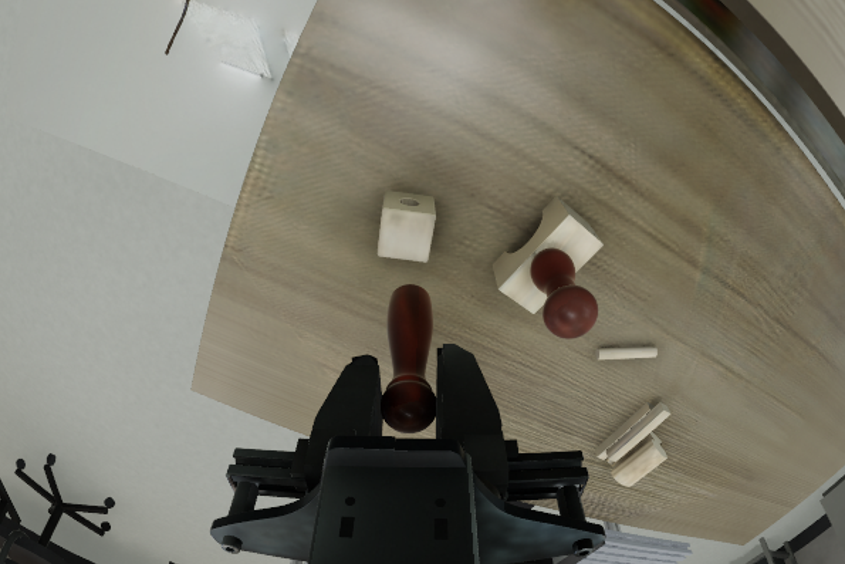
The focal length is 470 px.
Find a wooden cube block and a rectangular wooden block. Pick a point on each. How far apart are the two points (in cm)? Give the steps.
Wooden cube block: pixel (406, 230), depth ≈ 24.6 cm
Rectangular wooden block: pixel (514, 270), depth ≈ 26.1 cm
Gap in the image plane ≈ 6.4 cm
Depth gap = 26.1 - 24.6 = 1.5 cm
Distance = √(gap in the image plane² + depth gap²) = √(6.4² + 1.5²) = 6.6 cm
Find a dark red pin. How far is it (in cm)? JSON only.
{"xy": [406, 412], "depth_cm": 14.2}
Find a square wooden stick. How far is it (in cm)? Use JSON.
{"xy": [627, 441], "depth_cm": 36.8}
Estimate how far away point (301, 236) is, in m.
0.280
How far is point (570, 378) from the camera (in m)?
0.349
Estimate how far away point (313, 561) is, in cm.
6.8
